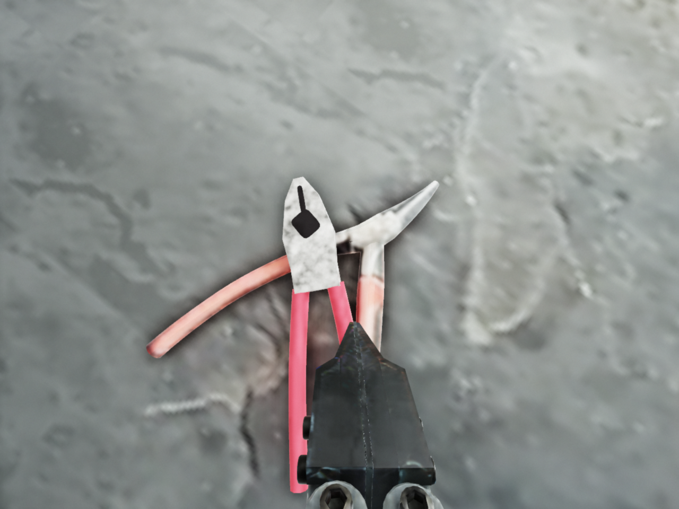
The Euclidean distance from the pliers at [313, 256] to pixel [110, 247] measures 13.6cm.
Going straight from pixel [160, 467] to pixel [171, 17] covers 29.8cm.
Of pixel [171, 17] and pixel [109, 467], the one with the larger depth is pixel [171, 17].
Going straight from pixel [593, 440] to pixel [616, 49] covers 26.0cm.
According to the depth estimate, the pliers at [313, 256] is 16.6cm from the camera.
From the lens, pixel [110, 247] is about 19.2cm away.
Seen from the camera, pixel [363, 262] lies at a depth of 17.7cm.
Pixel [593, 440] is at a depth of 17.8cm.
